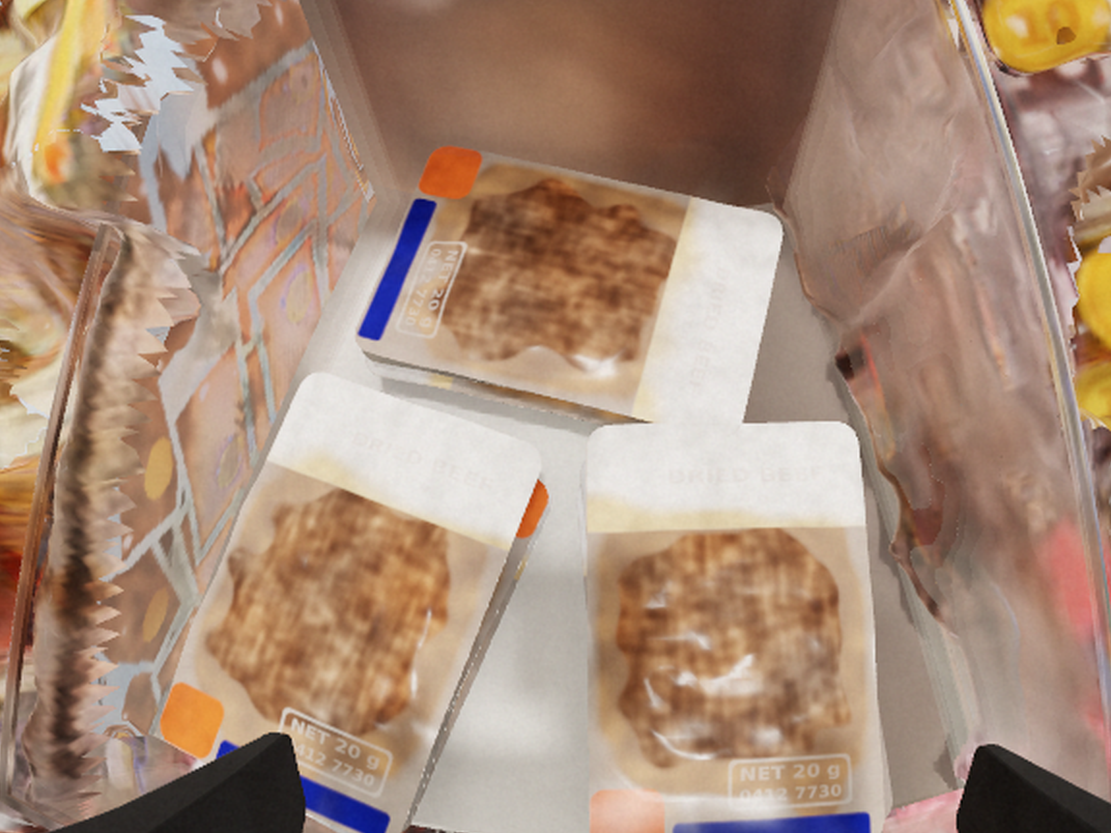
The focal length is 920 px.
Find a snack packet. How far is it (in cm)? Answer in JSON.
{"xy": [783, 667], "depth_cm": 23.9}
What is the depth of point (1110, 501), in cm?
19.0
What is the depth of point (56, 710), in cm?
17.5
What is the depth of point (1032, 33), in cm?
19.7
